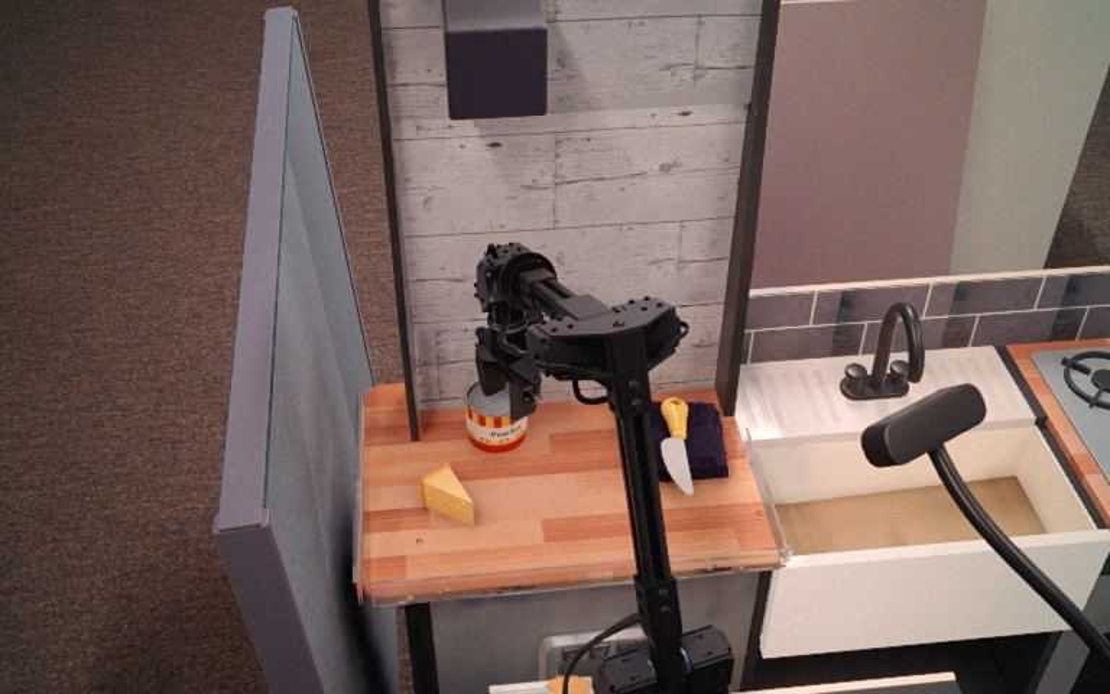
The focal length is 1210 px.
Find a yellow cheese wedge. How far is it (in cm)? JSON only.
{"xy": [440, 485], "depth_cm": 116.8}
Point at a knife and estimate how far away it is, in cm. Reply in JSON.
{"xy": [678, 412], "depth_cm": 125.7}
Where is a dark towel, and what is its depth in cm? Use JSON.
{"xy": [700, 440], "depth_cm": 124.8}
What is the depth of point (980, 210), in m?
2.02
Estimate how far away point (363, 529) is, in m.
1.17
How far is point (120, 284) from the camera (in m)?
2.33
